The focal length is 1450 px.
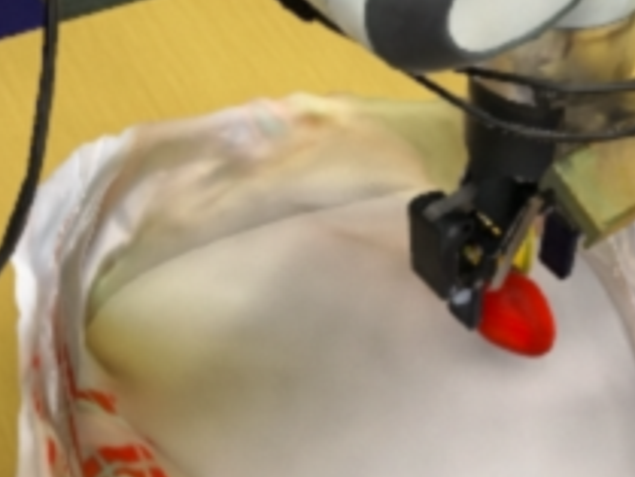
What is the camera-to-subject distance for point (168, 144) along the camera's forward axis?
0.838 metres

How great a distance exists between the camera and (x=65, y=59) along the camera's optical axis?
40.79 inches

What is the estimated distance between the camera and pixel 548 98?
64.8cm

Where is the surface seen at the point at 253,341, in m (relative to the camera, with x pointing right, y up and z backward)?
(-0.037, -0.060, -0.849)

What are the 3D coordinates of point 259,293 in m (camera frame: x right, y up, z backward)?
(-0.034, -0.033, -0.875)

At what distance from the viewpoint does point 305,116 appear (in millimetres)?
873

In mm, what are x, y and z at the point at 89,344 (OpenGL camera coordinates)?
(-130, -61, -841)

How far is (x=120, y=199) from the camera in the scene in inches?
33.04

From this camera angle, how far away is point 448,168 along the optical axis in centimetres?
91.5

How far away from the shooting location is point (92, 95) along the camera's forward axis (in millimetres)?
1009

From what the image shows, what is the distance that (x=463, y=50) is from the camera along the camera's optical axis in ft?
1.858

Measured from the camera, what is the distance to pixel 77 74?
1025 mm
